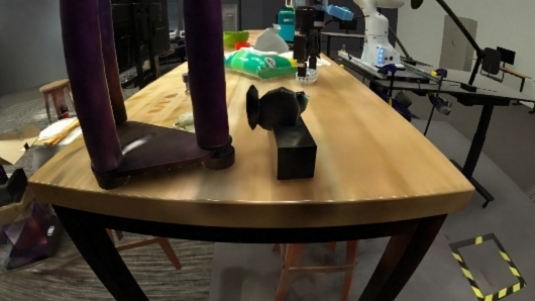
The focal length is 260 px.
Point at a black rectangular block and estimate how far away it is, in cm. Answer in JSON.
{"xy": [280, 116], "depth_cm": 29.6}
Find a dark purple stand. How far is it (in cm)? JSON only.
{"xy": [108, 143], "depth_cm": 22.9}
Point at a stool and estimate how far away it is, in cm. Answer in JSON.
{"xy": [288, 259], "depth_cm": 89.5}
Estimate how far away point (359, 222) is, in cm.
25.4
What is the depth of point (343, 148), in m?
0.334
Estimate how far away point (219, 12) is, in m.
0.225
